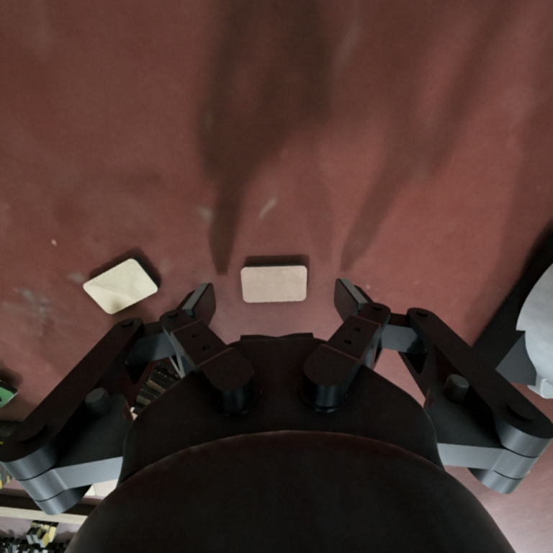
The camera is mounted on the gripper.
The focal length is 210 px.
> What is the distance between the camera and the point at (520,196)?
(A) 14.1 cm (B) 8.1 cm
(A)
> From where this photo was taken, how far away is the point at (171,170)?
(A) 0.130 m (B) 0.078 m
(A)
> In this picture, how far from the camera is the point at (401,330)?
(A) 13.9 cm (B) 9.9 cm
(B)
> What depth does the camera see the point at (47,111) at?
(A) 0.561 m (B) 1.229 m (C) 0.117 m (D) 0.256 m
(C)
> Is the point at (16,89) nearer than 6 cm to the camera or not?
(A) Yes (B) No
(B)
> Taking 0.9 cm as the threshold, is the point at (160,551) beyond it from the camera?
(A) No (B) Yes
(B)
